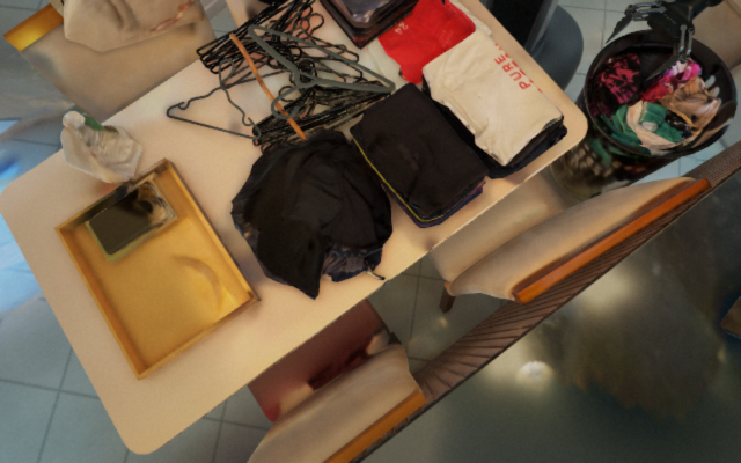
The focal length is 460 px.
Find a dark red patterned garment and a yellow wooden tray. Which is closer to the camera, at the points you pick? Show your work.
Dark red patterned garment: at (621, 82), depth ≈ 139.4 cm
Yellow wooden tray: at (173, 299), depth ≈ 109.9 cm
Depths: 109.9 < 139.4
Answer: yellow wooden tray
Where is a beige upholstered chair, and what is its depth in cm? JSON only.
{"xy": [505, 264], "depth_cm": 97.7}
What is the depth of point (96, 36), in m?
1.140
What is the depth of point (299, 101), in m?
1.138
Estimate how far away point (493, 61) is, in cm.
104.3
